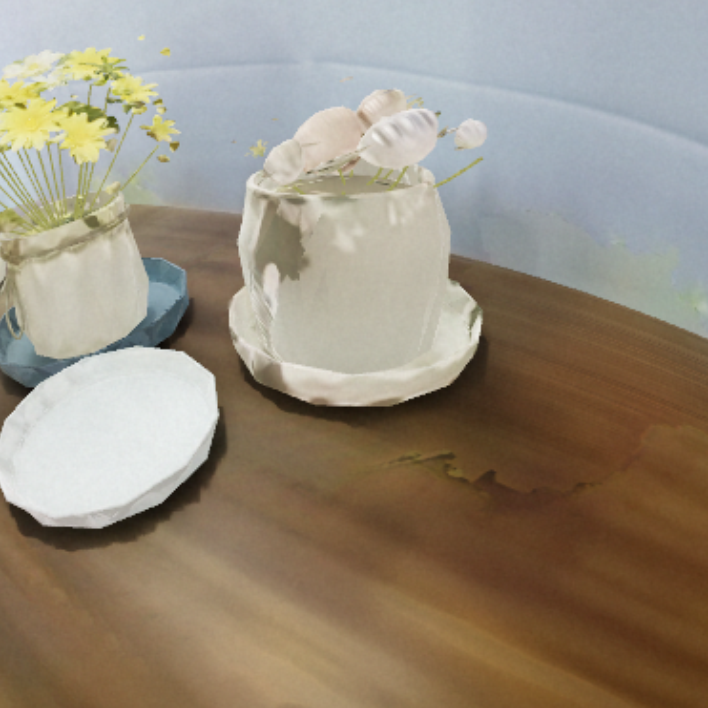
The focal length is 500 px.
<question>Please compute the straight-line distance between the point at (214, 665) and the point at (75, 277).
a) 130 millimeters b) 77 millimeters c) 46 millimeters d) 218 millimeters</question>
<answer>d</answer>
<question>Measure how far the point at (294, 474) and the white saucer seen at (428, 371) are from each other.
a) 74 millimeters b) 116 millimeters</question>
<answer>a</answer>
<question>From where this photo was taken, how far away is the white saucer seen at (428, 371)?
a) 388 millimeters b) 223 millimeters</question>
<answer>b</answer>
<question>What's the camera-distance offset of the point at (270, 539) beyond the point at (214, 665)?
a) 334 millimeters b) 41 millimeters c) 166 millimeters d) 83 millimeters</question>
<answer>b</answer>
